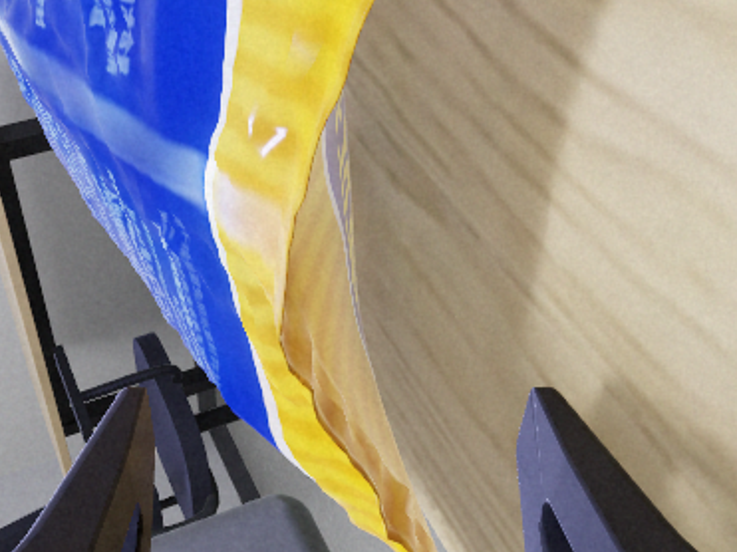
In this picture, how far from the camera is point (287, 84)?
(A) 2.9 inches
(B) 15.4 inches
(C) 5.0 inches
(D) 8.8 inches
C
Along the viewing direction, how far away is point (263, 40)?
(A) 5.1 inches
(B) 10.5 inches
A
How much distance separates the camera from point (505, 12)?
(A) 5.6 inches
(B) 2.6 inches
A
